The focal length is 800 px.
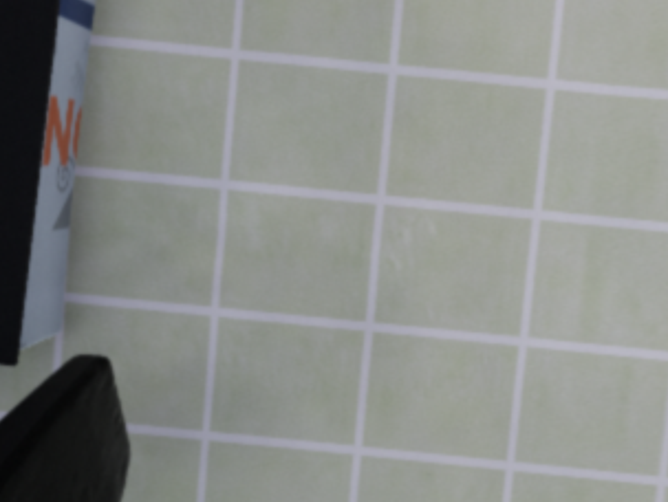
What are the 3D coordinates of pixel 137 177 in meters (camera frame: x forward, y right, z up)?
(0.247, -0.059, 0.023)

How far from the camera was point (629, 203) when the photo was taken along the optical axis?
233 mm

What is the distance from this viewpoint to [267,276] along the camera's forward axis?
247 millimetres

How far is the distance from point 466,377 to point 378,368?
0.03m

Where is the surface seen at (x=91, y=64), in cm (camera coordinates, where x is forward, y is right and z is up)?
(24.4, -7.2, 5.6)

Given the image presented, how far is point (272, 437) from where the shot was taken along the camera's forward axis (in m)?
0.25

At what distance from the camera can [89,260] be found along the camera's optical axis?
25.2 cm

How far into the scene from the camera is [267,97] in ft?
0.79

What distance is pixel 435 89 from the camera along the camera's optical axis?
0.24 m

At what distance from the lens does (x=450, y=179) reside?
239mm

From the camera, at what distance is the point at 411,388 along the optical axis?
247 millimetres

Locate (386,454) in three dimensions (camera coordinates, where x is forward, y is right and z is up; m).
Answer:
(0.251, 0.017, -0.063)

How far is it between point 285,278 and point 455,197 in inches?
2.26

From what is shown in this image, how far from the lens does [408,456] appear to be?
9.85 inches
